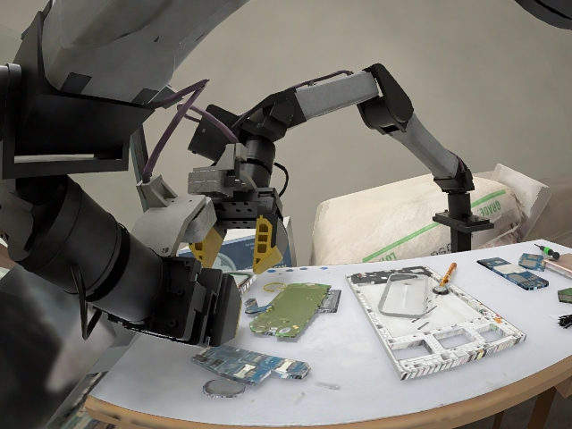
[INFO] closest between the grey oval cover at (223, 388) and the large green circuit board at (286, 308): The grey oval cover.
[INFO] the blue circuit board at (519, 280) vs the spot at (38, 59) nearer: The spot at (38, 59).
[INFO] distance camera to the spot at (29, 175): 9.6cm.
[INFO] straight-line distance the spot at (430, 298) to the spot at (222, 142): 32.4cm.
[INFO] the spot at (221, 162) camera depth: 30.3cm.
